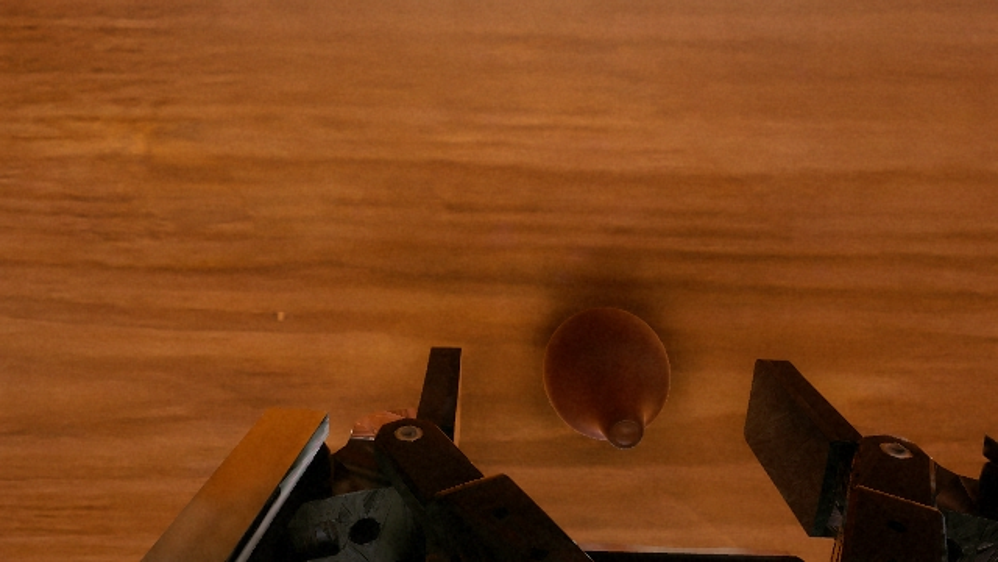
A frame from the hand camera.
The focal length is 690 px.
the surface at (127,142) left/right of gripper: left
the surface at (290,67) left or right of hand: left
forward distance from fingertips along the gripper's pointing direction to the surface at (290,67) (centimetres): 2
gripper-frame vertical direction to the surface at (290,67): up
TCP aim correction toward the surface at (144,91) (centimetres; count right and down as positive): -11, -7
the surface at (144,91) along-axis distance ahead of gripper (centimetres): 2
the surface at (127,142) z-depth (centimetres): 17
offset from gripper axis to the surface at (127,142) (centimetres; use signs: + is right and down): -12, -5
